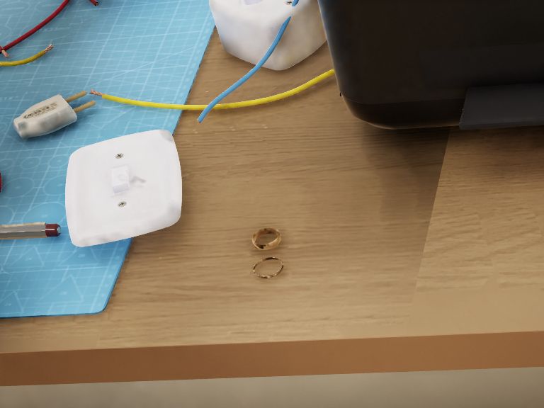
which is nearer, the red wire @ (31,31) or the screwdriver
screwdriver
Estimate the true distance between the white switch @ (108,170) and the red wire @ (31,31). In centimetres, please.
28
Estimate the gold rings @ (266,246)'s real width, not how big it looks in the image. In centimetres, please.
2
